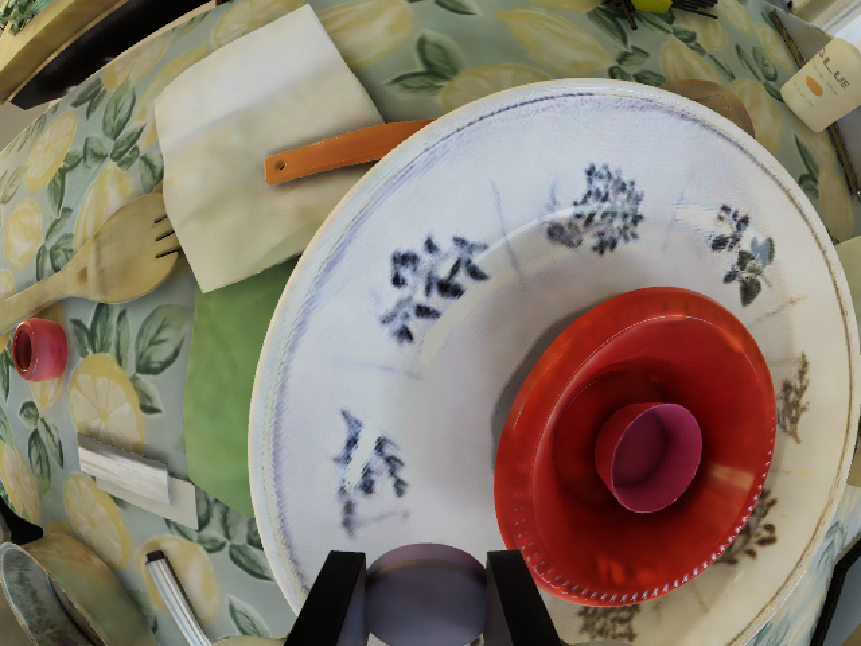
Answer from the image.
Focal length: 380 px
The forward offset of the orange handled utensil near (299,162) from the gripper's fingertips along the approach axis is 114 mm.
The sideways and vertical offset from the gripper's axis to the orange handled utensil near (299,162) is 69 mm left and 146 mm up.
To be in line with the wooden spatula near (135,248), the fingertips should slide 183 mm left.
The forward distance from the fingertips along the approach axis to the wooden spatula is 116 mm.
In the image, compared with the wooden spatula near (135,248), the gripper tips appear lower.
